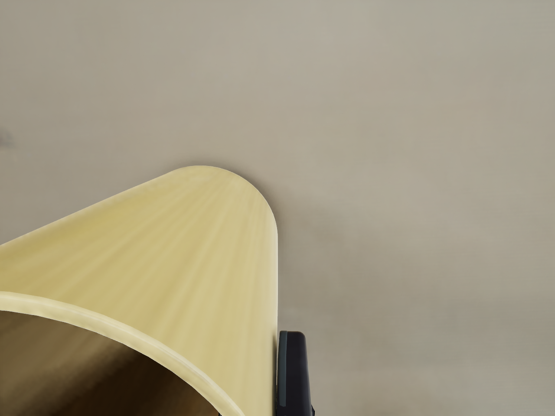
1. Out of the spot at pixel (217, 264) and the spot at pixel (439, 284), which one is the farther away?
the spot at pixel (439, 284)
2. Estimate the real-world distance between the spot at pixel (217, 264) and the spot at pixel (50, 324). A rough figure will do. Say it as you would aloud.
three inches
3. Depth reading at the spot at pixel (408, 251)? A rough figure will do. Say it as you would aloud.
seven inches
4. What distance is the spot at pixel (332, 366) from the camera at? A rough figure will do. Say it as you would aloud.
eight inches
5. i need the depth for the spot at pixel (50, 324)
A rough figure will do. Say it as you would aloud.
four inches
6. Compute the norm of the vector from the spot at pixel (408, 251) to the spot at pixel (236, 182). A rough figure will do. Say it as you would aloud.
four inches
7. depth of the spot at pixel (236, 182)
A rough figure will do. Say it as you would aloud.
six inches
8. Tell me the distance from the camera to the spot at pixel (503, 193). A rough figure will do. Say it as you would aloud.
seven inches
